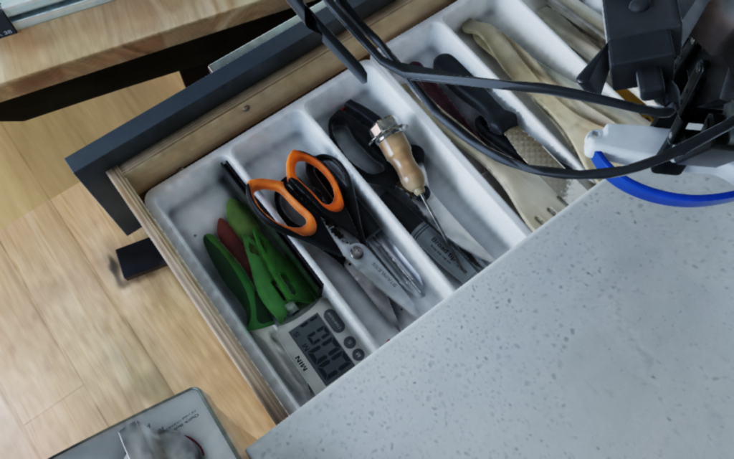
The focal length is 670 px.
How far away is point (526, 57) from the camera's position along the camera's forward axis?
0.763 metres

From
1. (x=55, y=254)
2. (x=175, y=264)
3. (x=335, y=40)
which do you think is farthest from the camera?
(x=55, y=254)

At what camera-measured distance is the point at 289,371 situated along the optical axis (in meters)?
0.642

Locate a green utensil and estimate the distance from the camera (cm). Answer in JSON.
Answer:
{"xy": [217, 254], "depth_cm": 67.6}

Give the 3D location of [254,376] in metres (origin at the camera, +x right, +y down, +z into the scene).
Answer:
(-0.095, 0.125, 0.564)

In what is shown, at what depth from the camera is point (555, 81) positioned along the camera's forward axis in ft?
2.452

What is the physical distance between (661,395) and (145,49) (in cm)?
68.0

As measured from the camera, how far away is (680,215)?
1.806ft

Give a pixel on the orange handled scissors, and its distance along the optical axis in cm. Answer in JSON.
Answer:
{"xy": [313, 232], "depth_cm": 64.8}

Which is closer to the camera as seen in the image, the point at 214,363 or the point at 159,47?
the point at 159,47

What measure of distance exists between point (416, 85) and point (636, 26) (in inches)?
4.33

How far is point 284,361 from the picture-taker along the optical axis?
0.645 metres

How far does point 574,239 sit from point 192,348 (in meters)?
1.050

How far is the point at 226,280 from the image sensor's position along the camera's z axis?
669 millimetres

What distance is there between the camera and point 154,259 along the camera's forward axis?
142.1cm

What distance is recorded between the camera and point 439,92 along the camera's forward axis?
0.763 meters

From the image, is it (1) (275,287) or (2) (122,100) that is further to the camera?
(2) (122,100)

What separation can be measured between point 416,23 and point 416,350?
419 mm

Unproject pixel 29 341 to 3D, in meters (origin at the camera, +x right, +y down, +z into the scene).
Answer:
(-0.716, 0.236, 1.413)
